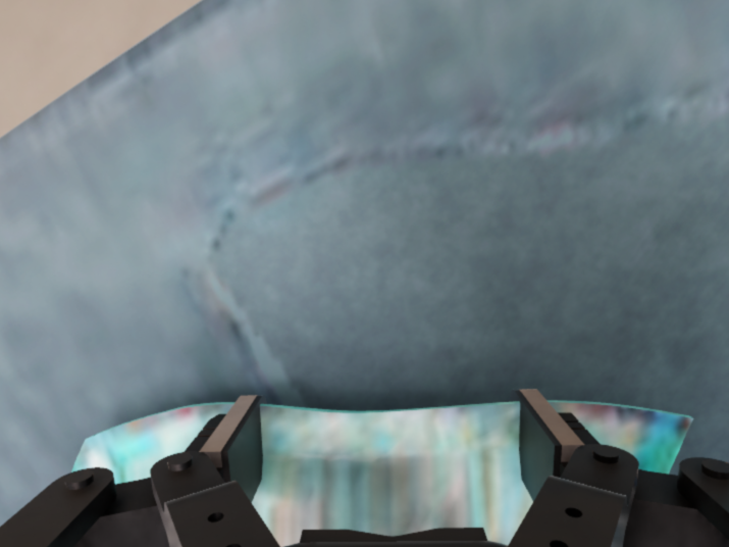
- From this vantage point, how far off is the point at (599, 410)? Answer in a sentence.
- The camera is 13.1 centimeters from the point at (599, 410).
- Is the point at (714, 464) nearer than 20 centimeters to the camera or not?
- yes
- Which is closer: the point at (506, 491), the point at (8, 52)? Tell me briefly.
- The point at (506, 491).
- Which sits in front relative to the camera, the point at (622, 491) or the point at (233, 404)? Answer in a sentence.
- The nearer one is the point at (622, 491).
